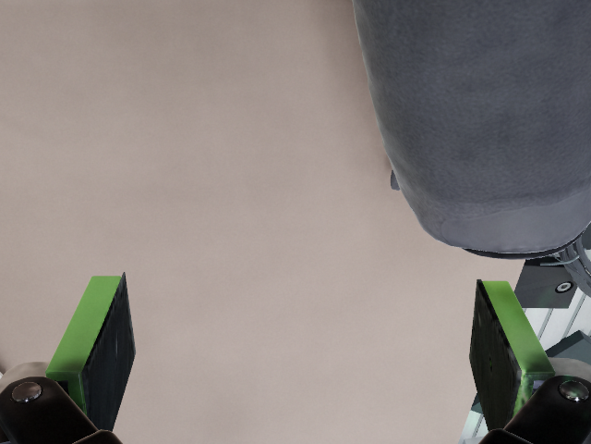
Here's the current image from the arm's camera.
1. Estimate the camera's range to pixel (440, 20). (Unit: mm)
209 mm
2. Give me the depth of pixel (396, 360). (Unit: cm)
46.3 cm
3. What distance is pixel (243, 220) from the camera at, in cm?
34.9 cm
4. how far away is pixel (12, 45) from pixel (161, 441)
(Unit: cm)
30.7 cm
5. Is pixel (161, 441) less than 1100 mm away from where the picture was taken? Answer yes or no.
yes
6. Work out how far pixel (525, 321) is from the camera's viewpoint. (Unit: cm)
15.3 cm
